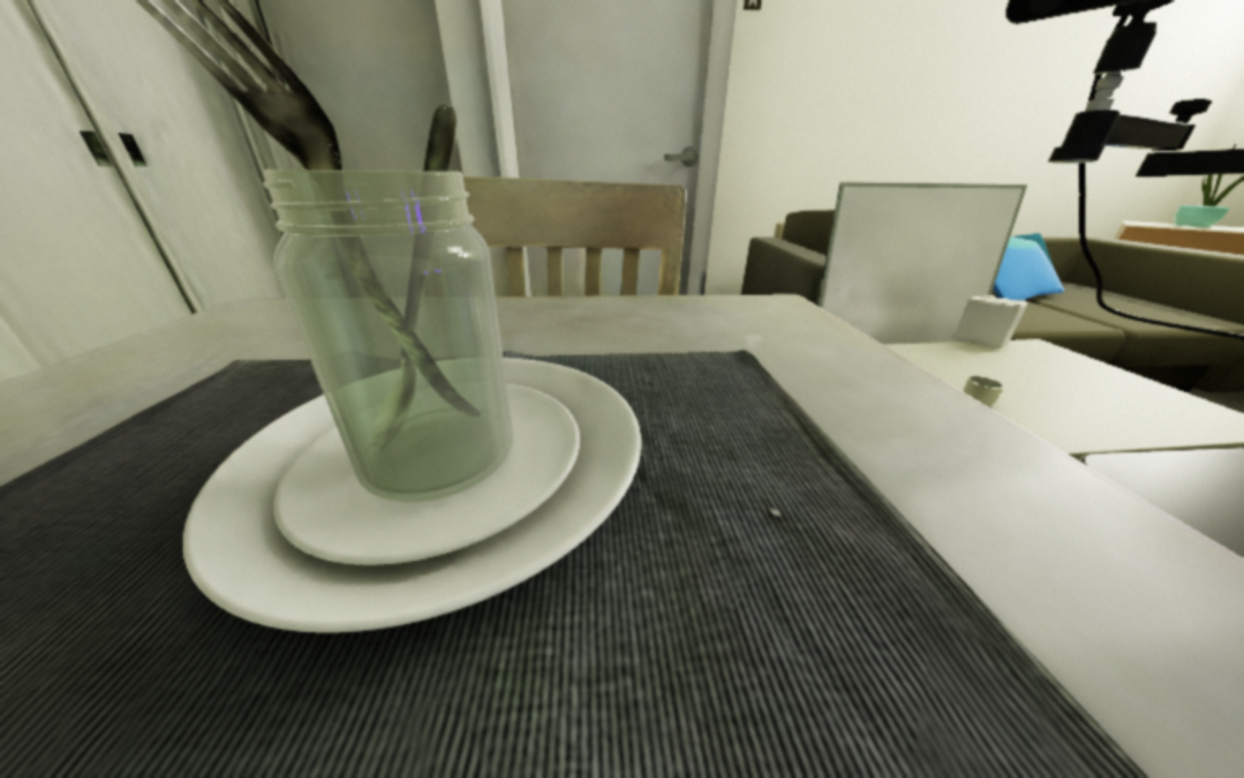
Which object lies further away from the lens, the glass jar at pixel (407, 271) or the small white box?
The small white box.
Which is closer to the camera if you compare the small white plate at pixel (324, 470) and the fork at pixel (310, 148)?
The fork.
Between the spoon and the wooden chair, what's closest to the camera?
The spoon.
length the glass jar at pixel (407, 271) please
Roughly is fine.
Around 13 cm.
